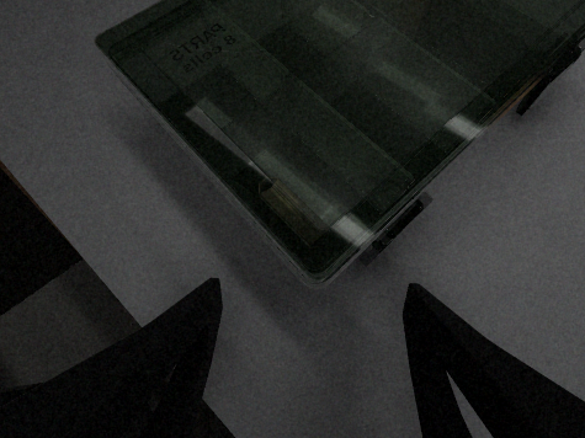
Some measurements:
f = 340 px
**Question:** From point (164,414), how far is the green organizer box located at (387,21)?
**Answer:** 157 millimetres

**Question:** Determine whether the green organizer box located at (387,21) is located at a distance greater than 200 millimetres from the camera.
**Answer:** No

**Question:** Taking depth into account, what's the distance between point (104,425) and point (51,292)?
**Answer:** 624 millimetres

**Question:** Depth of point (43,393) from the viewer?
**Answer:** 58 millimetres

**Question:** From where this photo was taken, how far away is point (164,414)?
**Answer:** 93 millimetres

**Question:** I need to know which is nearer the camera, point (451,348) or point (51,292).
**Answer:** Point (451,348)

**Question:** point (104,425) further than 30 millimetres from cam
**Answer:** Yes

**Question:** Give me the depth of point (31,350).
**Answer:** 537 millimetres

